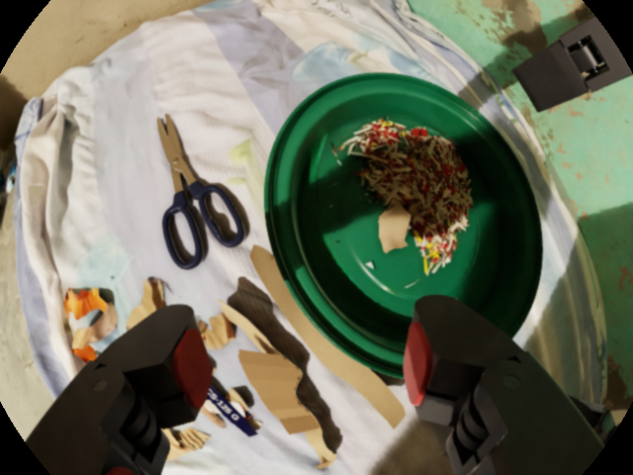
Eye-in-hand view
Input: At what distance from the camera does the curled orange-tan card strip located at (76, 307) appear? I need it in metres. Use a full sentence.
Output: The distance between the lens and the curled orange-tan card strip located at (76, 307) is 0.197 m.
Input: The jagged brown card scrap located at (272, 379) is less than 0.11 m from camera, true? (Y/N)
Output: N.
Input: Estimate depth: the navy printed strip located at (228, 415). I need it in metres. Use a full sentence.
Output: The scene depth at the navy printed strip located at (228, 415) is 0.209 m.
